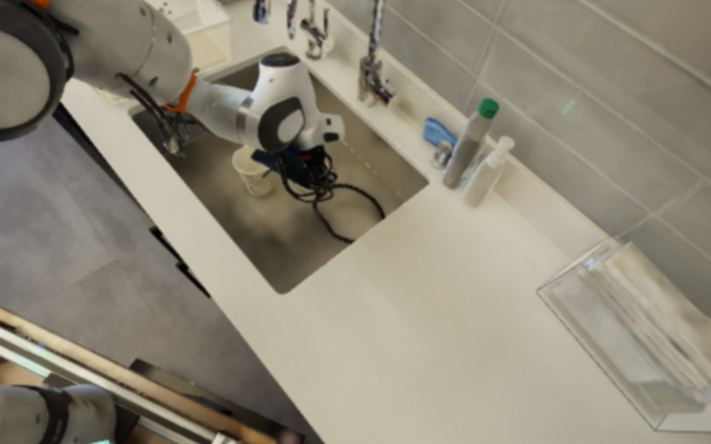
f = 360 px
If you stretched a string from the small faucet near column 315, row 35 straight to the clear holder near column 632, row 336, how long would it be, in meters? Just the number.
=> 0.908
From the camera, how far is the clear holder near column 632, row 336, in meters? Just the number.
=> 0.527
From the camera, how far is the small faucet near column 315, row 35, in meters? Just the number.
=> 0.897
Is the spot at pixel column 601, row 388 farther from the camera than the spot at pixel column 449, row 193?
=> No.
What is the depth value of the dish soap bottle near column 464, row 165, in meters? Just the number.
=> 0.710
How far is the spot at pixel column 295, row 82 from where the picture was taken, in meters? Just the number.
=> 0.653
